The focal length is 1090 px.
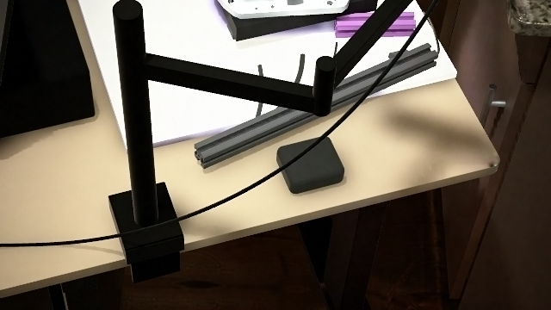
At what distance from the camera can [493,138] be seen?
1673 millimetres

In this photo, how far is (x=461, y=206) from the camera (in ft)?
6.26

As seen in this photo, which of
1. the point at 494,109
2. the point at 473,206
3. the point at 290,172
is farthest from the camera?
the point at 473,206

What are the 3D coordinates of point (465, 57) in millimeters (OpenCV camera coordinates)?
(339, -174, 1945)

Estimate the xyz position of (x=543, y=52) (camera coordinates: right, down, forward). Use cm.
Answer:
(35.9, -13.8, 145.9)

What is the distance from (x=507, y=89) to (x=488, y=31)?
0.614ft

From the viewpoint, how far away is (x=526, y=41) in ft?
4.90

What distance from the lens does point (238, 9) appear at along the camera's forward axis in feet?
4.74

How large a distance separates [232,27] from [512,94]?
41.8cm

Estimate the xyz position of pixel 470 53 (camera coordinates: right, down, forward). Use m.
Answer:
(0.339, -0.176, 1.897)

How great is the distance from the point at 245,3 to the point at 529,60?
1.283 feet

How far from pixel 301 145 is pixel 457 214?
0.67m

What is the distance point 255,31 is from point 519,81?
0.38m

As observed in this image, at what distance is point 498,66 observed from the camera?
1667mm

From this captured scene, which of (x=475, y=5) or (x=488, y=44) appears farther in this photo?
(x=475, y=5)

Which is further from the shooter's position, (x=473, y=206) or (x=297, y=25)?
(x=473, y=206)

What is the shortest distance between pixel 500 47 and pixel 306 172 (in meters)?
0.48

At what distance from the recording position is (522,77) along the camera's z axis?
1508 millimetres

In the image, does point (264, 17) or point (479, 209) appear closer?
point (264, 17)

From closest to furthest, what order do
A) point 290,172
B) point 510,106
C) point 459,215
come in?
point 290,172 < point 510,106 < point 459,215

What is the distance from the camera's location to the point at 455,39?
2.05 meters

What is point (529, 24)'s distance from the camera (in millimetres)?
1376

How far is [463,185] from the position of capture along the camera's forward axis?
6.237 ft
